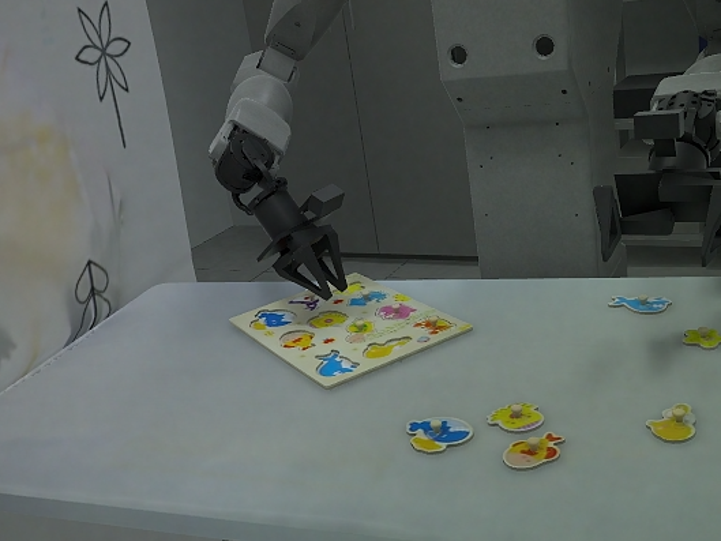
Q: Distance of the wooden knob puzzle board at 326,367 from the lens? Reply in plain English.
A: 109.1 cm, roughly.
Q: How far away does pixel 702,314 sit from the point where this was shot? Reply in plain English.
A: It's 108.5 cm away.
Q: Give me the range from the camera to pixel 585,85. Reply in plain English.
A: Approximately 121.8 cm.
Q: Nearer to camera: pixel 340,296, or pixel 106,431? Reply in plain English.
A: The closer one is pixel 106,431.
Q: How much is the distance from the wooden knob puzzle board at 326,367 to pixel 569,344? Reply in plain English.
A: Estimated: 29.2 cm.
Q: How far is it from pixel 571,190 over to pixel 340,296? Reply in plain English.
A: 36.5 cm
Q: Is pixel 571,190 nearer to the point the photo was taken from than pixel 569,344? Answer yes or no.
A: No
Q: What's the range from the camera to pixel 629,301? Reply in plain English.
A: That's 114.0 cm.
